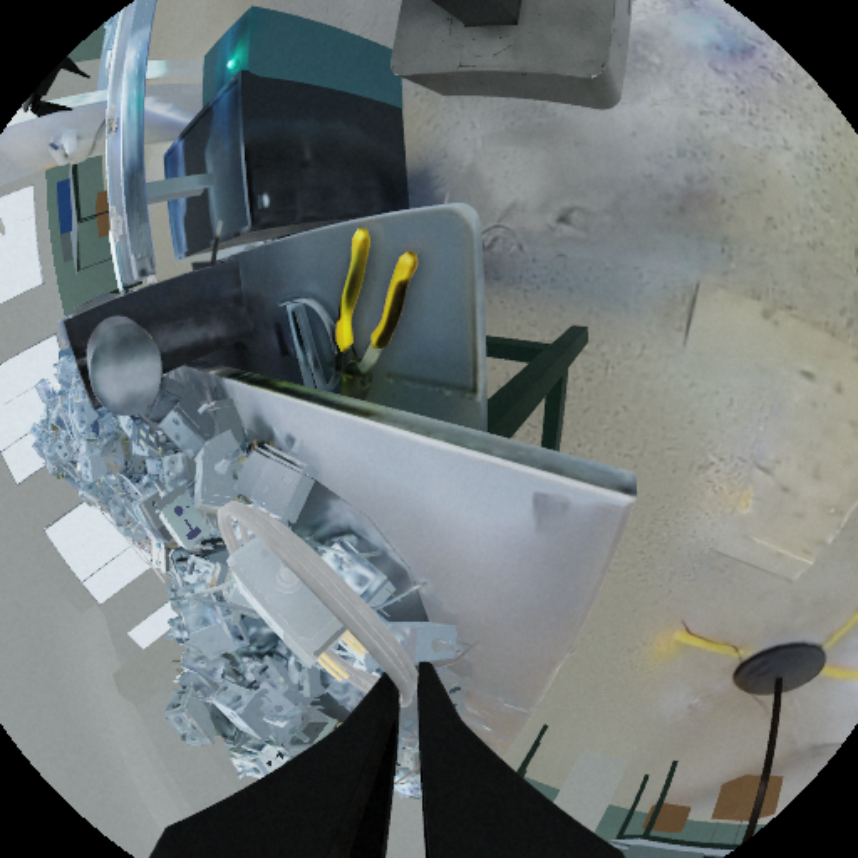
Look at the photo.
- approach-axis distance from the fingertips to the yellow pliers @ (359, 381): 192 mm
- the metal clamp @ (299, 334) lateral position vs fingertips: left: 108 mm
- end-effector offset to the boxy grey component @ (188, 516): left: 151 mm, up: 2 mm, forward: 110 mm
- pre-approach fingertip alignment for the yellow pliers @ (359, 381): left: 47 mm, up: 87 mm
